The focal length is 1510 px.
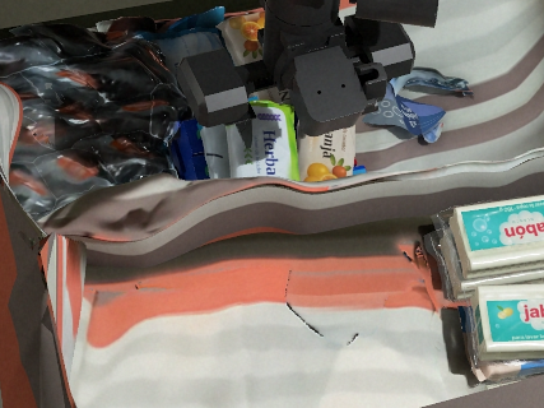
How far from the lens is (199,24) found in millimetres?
1446

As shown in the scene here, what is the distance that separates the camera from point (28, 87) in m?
1.360

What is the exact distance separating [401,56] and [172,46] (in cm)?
27.9

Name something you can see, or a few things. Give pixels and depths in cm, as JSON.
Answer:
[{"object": "blue patterned packaging", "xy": [403, 115], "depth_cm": 144.0}, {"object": "white soap bar", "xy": [522, 323], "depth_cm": 118.9}]

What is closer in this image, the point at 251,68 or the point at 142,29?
the point at 251,68

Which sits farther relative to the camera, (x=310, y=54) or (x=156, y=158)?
(x=156, y=158)

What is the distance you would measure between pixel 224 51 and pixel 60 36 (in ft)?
0.827

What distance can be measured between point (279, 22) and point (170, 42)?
28.1 centimetres

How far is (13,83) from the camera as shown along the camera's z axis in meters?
1.367

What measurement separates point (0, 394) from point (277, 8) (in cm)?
37.9

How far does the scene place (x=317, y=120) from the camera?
44.94 inches

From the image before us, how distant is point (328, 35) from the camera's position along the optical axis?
3.794 ft

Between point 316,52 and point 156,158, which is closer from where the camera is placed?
point 316,52

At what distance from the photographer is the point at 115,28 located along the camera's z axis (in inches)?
56.07

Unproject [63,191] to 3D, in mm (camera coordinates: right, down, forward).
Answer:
(-181, -11, 1306)

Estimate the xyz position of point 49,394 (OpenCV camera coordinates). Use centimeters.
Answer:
(-12.8, 11.0, 86.5)

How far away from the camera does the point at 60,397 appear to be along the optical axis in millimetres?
863

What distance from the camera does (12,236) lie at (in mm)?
928
